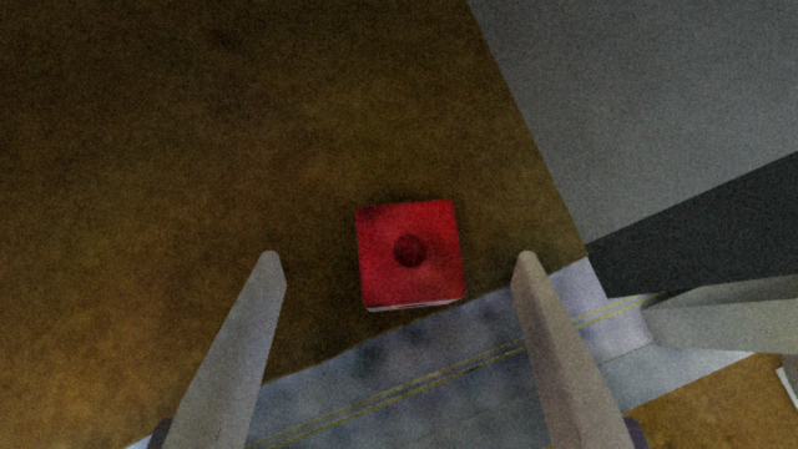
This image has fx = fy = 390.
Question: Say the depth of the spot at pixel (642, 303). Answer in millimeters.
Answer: 163

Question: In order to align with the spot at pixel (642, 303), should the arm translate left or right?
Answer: right

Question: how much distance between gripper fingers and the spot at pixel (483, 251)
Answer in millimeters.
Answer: 48

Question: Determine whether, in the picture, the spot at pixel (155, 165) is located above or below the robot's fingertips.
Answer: above

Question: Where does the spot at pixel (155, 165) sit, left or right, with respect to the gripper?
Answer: left

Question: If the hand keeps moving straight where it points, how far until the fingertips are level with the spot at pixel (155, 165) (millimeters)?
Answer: 54

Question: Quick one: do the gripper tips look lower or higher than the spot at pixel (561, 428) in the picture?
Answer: higher

